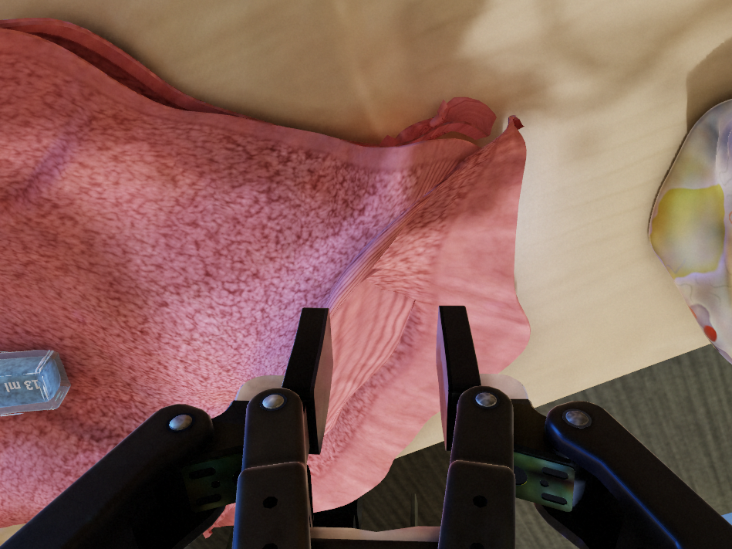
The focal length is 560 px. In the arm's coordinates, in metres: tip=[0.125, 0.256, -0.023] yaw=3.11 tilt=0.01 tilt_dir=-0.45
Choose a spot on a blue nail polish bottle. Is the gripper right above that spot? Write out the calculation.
Blue nail polish bottle: pixel (34, 377)
Where the gripper would land: (388, 243)
Error right in the picture ≈ -0.193 m
Error up in the picture ≈ -0.098 m
Picture right, in the arm's axes = (cos(yaw), sin(yaw)) = (cos(3.11), sin(3.11)) = (-1.000, 0.032)
Picture up, in the arm's axes = (-sin(yaw), cos(yaw)) = (-0.032, -1.000)
Move = error right × picture right + error up × picture up = -0.193 × (-1.000, 0.032) + (-0.098) × (-0.032, -1.000) = (0.196, 0.092) m
Target = tip + move = (0.125, 0.256) + (0.196, 0.092) = (0.321, 0.348) m
Distance to move = √(0.196² + 0.092²) = 0.217 m
Lined up (within 0.02 m)? 0.217 ≥ 0.02, so no
